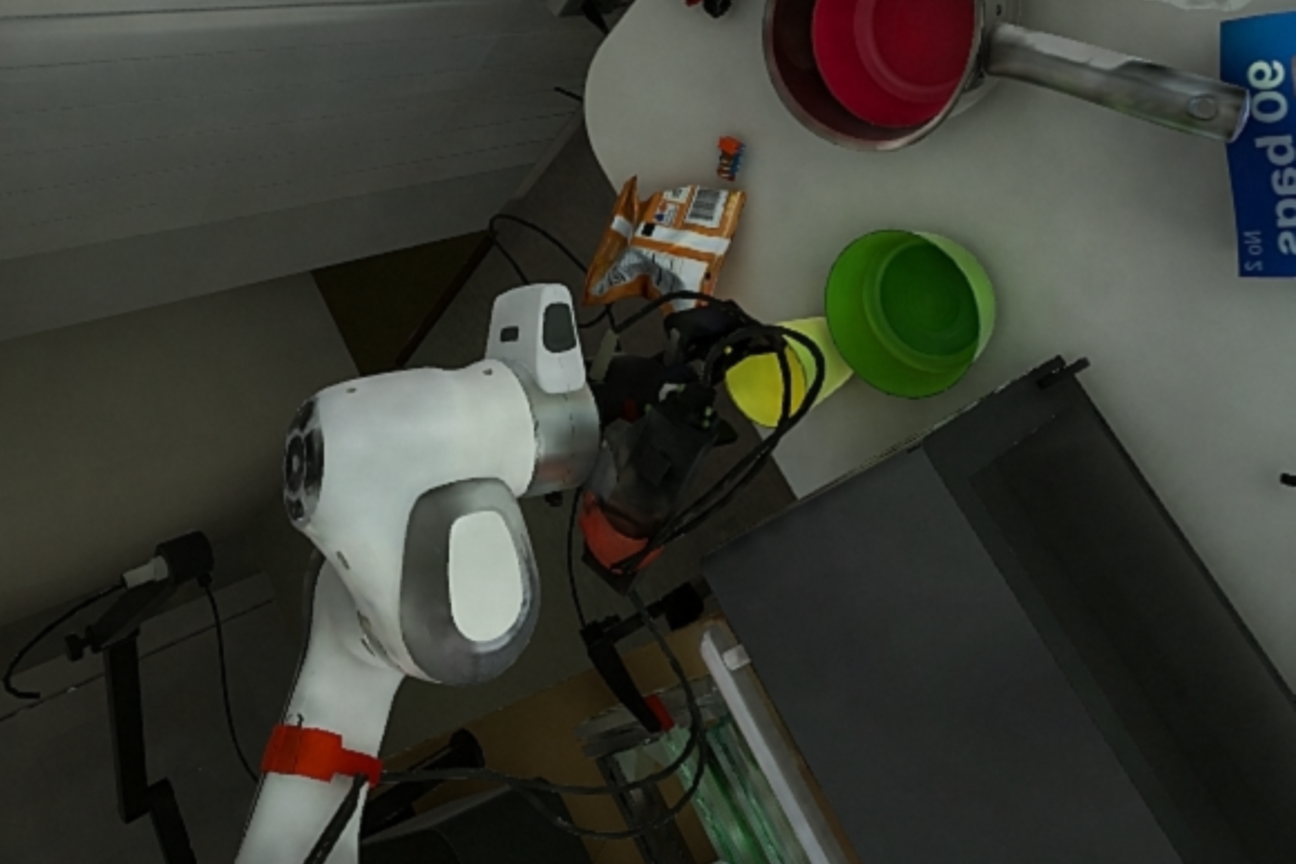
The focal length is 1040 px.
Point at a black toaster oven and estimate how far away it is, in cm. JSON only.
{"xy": [1033, 693], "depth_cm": 52.5}
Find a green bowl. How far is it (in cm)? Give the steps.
Location: (890, 284)
Opposite edges: (825, 314), (994, 314)
Size in pixels = 994 - 825 = 169 px
Real size: about 11.9 cm
Distance = focal length * real size / size in pixels = 1040 * 11.9 / 169 = 73.2 cm
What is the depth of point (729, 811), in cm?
104.9
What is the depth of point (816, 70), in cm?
73.2
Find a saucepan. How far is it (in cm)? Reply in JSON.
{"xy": [993, 50], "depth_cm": 60.2}
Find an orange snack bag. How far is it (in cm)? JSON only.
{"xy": [698, 235], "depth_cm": 85.1}
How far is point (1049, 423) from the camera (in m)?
0.619
